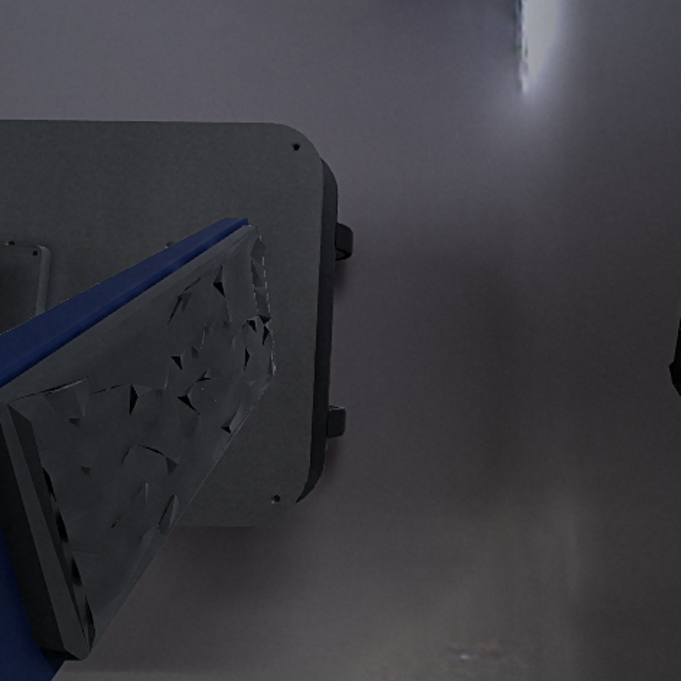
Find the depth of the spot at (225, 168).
About 80.5 cm.
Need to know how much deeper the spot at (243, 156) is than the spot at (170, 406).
About 73.2 cm.
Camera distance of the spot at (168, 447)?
About 6.9 cm.
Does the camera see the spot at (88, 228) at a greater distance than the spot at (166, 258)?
Yes.
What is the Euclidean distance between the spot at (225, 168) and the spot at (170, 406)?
About 78.5 cm.
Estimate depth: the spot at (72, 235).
About 84.7 cm.
